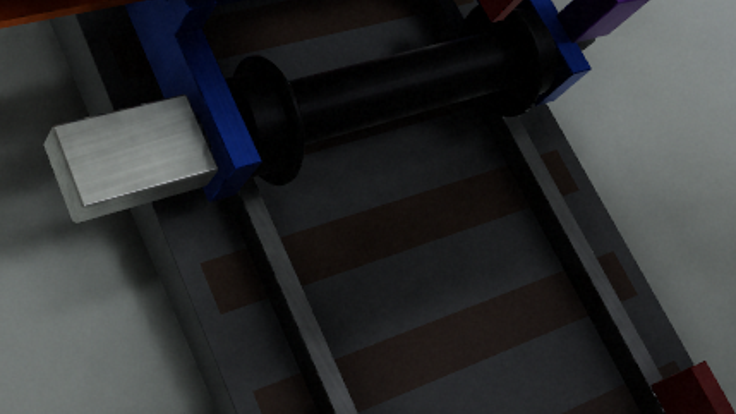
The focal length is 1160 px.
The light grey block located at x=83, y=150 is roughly 2.3 centimetres across.
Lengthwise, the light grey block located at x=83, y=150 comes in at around 3.8 centimetres.
